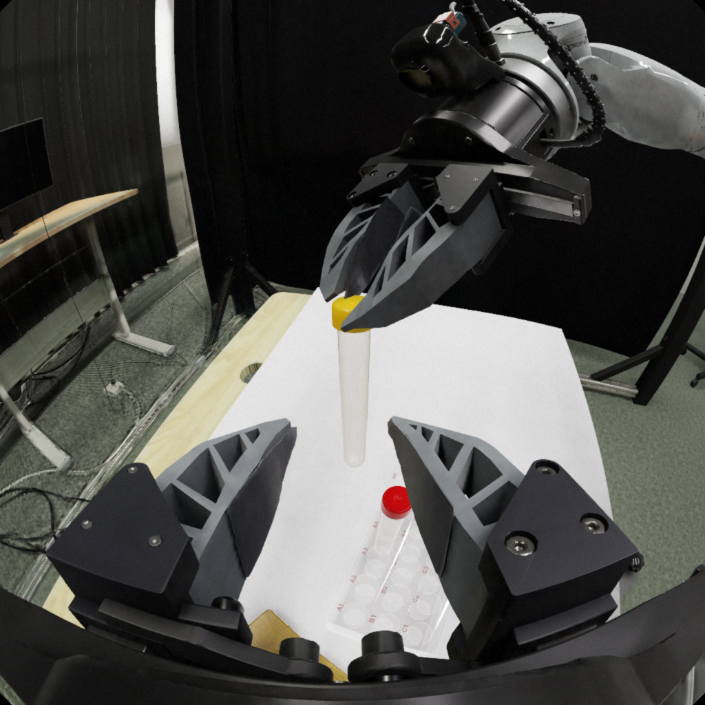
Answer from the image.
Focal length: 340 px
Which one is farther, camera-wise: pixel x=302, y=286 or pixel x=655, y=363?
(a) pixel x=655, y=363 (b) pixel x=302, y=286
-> b
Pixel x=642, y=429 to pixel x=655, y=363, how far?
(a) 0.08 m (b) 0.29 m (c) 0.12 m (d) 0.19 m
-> b
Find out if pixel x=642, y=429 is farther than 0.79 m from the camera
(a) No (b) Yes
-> b
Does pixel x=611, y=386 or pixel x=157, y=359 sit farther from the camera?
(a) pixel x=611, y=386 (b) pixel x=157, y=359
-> b
